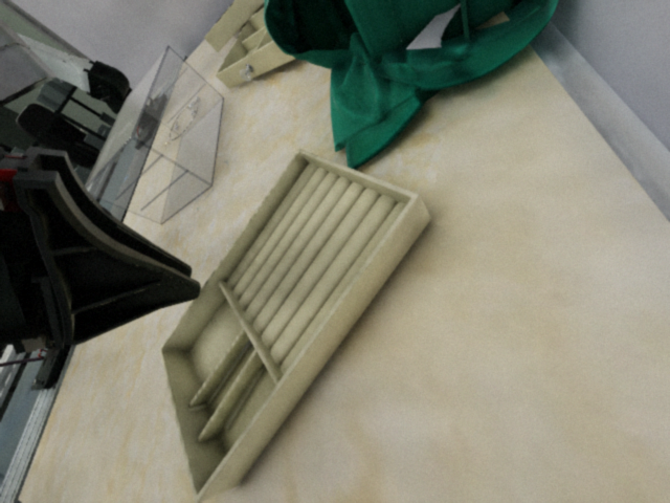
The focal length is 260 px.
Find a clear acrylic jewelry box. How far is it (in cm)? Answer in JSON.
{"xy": [127, 172], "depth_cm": 33.5}
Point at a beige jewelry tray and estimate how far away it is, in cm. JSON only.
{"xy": [314, 279], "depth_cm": 18.4}
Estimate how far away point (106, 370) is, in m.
0.349
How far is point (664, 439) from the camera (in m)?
0.091
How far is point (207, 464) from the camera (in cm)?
17.4
